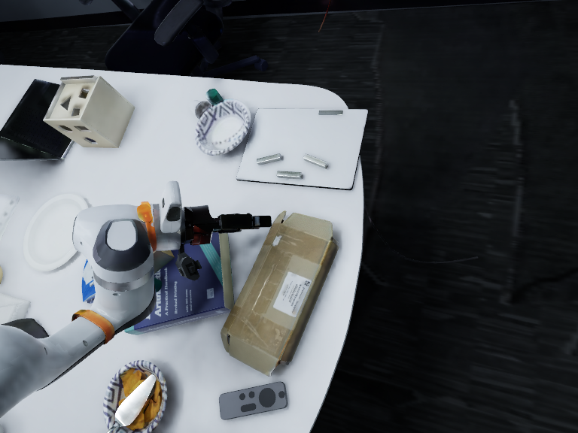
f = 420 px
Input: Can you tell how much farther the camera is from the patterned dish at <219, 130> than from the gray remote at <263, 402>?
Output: About 30.2 centimetres.
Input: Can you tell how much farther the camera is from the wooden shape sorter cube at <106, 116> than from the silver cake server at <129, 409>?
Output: About 29.6 centimetres.
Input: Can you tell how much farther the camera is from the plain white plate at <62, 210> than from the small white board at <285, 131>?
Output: About 15.8 centimetres.
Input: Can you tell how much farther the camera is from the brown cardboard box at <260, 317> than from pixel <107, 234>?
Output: About 13.9 centimetres.
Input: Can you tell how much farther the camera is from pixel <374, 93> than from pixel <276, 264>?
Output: About 105.5 centimetres.
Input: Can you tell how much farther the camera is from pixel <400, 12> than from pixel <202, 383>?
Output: About 117.8 centimetres.
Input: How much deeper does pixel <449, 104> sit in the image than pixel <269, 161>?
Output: About 77.0 centimetres.
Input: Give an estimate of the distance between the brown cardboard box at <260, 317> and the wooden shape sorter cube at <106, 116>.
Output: About 72.2 centimetres.
